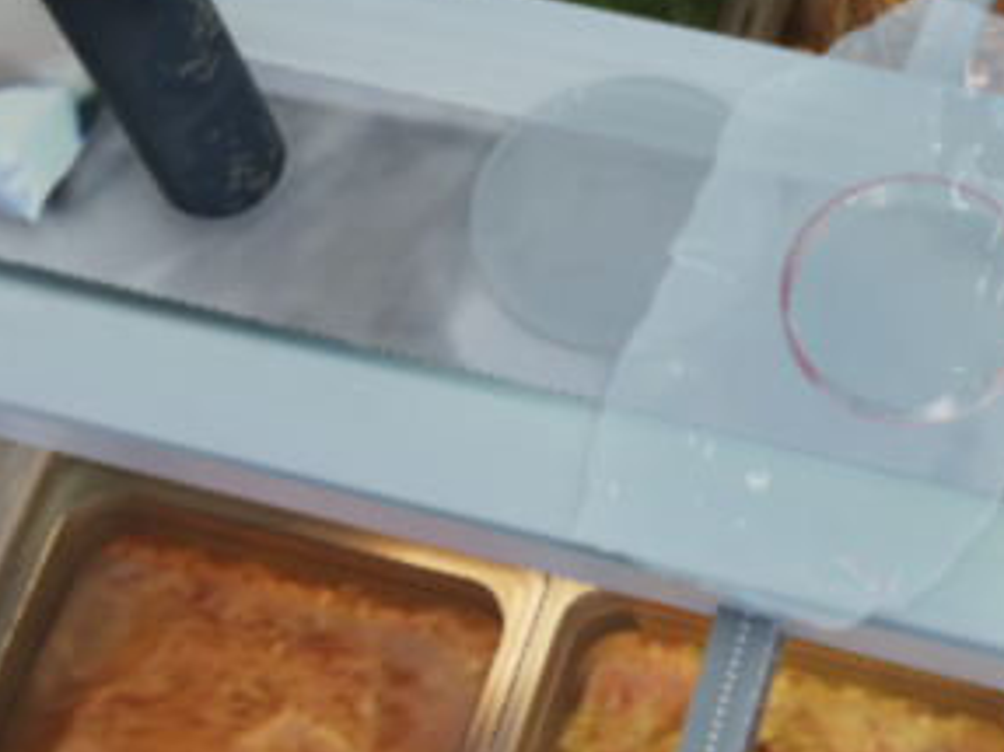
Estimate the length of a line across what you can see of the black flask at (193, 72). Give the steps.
True size ≈ 6.1 cm
Opposite edges: (113, 115), (237, 50)
Apparent size = sqrt((237 - 113)^2 + (115 - 50)^2) = 140 px
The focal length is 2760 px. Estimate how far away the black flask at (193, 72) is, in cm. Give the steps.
Depth = focal length * true size / apparent size = 2760 * 6.1 / 140 = 120.3 cm
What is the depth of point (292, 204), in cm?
130.9
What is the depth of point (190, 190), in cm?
128.0
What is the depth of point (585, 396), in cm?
125.1
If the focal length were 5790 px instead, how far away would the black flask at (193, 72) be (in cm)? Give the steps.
Depth = focal length * true size / apparent size = 5790 * 6.1 / 140 = 252.3 cm
